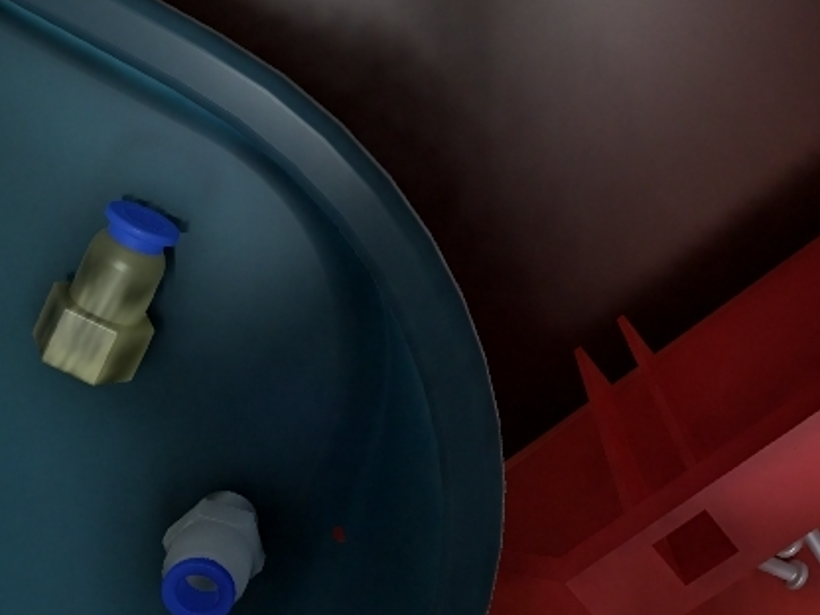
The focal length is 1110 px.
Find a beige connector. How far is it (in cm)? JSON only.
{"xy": [79, 330], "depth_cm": 15.4}
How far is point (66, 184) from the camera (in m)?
0.161
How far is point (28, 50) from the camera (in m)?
0.154
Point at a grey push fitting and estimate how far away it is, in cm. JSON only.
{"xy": [217, 550], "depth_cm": 16.1}
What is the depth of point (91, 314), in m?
0.155
